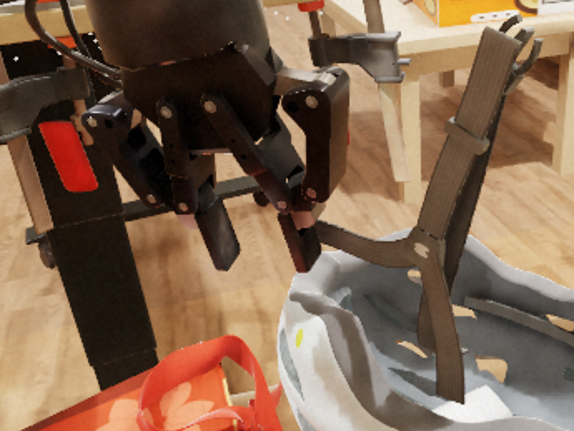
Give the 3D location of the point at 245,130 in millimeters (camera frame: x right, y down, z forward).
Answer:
(-19, -39, 329)

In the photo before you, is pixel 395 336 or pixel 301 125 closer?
pixel 301 125

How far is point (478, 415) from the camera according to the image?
1.472 feet

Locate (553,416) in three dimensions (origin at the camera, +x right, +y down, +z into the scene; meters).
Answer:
(0.176, 0.133, 0.443)

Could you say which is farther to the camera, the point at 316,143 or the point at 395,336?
the point at 395,336

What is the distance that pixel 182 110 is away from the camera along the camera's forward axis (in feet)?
1.105

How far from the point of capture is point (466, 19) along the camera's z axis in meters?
1.754

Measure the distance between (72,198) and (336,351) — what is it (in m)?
0.547

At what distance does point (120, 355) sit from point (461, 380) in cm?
67.3

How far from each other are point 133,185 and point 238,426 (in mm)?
211

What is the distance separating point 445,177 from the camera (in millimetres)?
305

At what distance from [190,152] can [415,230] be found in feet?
0.386

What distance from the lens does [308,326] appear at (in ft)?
1.225

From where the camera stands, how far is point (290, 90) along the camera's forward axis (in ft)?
1.016

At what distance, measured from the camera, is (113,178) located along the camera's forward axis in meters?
0.828

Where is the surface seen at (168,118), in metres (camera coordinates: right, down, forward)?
(-0.054, -0.045, 0.337)

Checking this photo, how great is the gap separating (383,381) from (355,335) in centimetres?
2.8

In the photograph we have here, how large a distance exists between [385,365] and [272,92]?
243 millimetres

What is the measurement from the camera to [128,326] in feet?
2.994

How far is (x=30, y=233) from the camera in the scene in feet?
5.874
